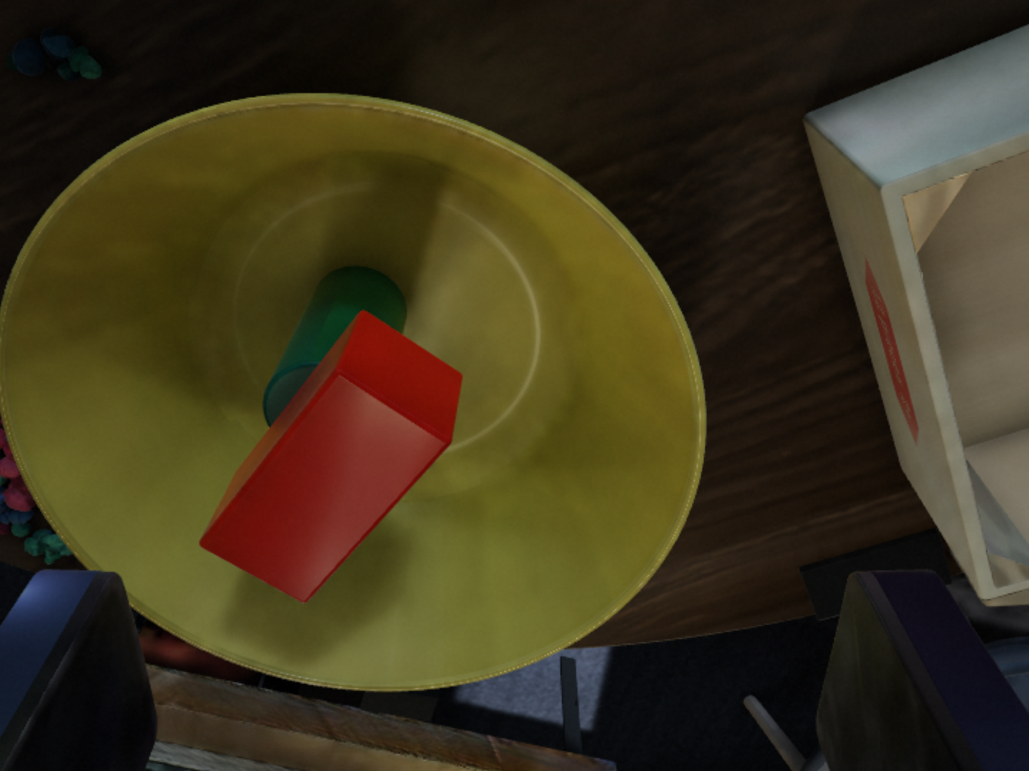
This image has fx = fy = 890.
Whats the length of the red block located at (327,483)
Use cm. around 6.6 centimeters
